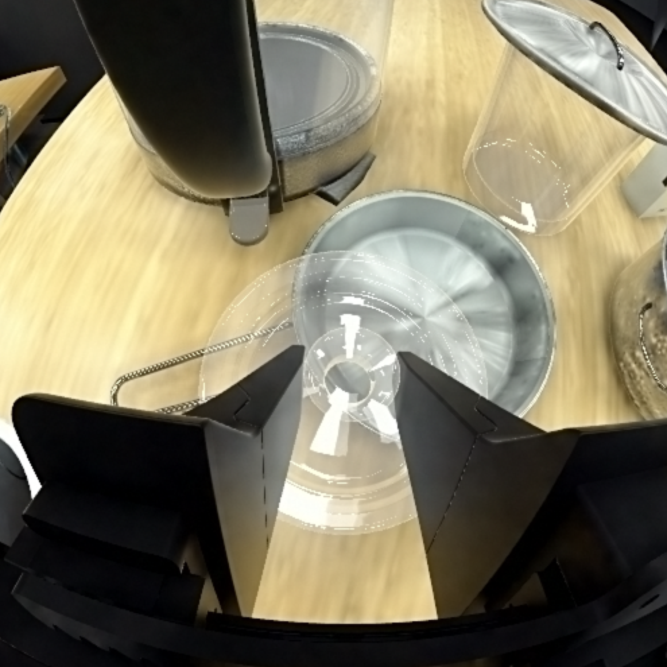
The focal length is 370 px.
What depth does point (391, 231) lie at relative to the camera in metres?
0.19

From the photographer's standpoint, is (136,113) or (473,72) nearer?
(136,113)

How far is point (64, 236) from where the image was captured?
181mm

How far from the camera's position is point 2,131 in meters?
0.34

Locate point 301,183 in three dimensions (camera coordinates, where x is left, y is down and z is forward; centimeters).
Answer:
(1.6, -7.7, 18.2)

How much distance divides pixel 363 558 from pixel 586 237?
0.743ft

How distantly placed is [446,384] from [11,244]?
26.6cm

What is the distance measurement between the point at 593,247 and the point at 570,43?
13.7 cm

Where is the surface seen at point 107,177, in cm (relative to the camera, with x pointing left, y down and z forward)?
(14.6, -10.1, 19.7)

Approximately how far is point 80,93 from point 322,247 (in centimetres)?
173.9

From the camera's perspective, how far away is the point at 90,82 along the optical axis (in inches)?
41.65

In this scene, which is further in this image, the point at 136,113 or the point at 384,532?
the point at 384,532

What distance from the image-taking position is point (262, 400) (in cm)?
6.8

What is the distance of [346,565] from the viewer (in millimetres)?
136

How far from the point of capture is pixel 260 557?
0.217 feet

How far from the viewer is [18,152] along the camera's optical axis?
1.14 metres

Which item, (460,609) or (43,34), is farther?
(43,34)

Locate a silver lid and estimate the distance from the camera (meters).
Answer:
[559, 43], 0.099 meters
